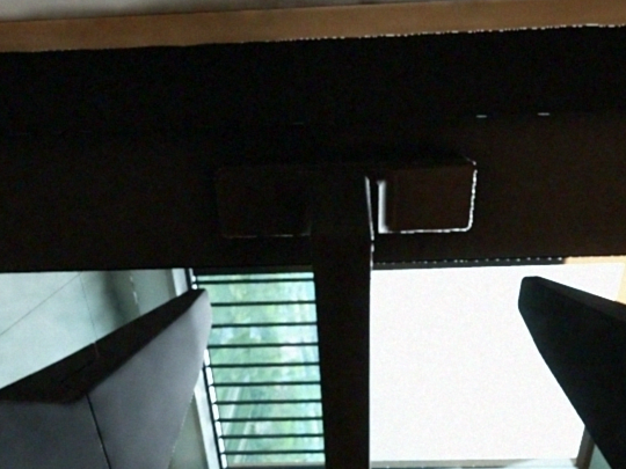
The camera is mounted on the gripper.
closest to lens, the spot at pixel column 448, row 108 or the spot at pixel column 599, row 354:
spot at pixel column 599, row 354
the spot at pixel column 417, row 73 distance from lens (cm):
16.7
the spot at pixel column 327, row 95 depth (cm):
17.1
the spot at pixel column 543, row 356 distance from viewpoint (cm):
10.0
